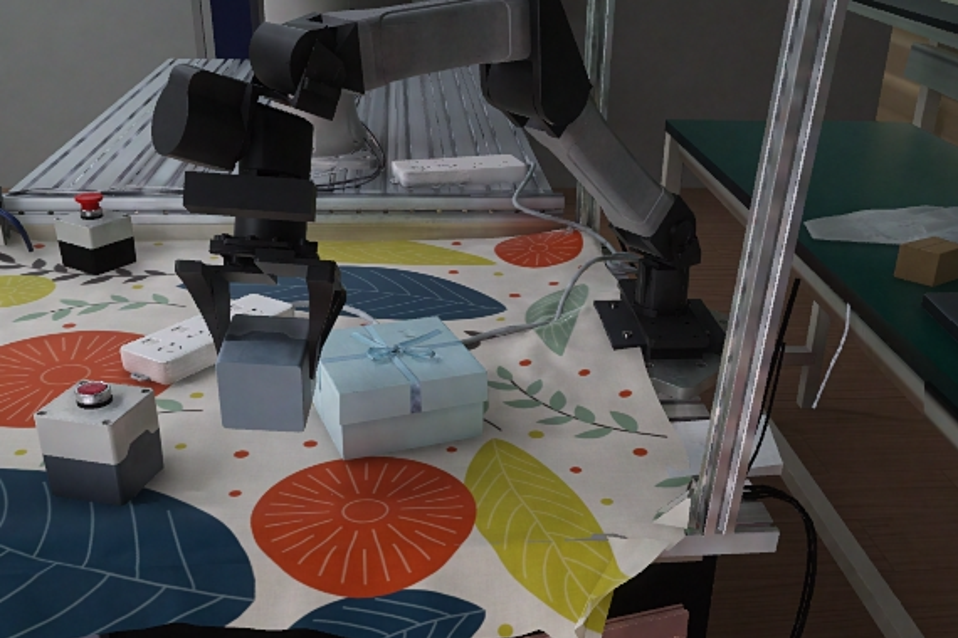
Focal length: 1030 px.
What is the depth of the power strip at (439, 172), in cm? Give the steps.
Real span ≈ 21.1 cm
Edges: (391, 175), (525, 167)
Span in the image = √((525 − 391)² + (175 − 167)²) = 134 px
Depth = focal length × real span ÷ span in the image = 1030 × 21.1 ÷ 134 = 162.2 cm
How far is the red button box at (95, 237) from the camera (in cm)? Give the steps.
Real span ≈ 10.9 cm
Edges: (87, 193), (103, 273)
Span in the image = √((103 − 87)² + (273 − 193)²) = 82 px
Depth = focal length × real span ÷ span in the image = 1030 × 10.9 ÷ 82 = 136.9 cm
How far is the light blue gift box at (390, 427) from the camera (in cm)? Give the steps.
Real span ≈ 15.1 cm
Edges: (322, 421), (472, 436)
Span in the image = √((472 − 322)² + (436 − 421)²) = 151 px
Depth = focal length × real span ÷ span in the image = 1030 × 15.1 ÷ 151 = 103.0 cm
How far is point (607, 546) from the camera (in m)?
0.886
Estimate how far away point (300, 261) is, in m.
0.783
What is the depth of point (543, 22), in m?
0.914
